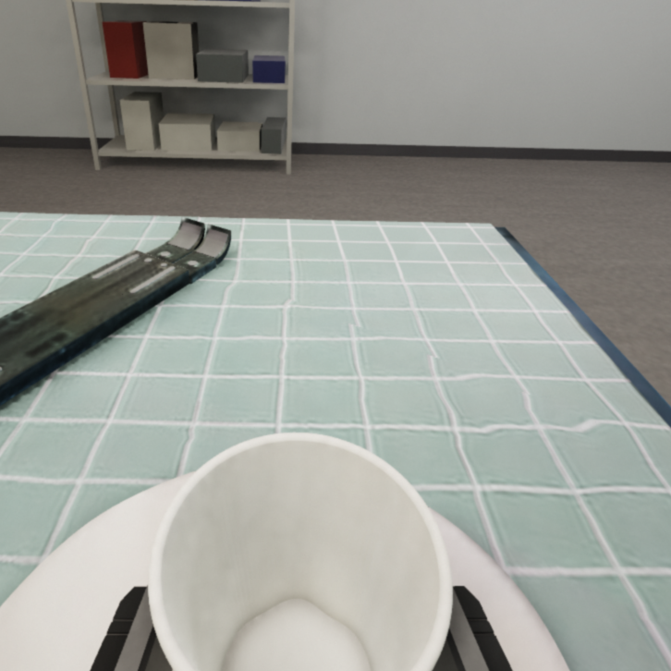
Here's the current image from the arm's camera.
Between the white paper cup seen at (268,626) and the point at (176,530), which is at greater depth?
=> the white paper cup seen at (268,626)
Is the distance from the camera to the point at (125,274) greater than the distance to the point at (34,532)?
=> yes
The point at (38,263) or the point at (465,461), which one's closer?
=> the point at (465,461)
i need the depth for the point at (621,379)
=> 12.9 inches
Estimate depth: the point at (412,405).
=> 11.5 inches
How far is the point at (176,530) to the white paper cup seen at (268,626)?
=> 3.0 inches
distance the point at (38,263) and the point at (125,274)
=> 3.8 inches
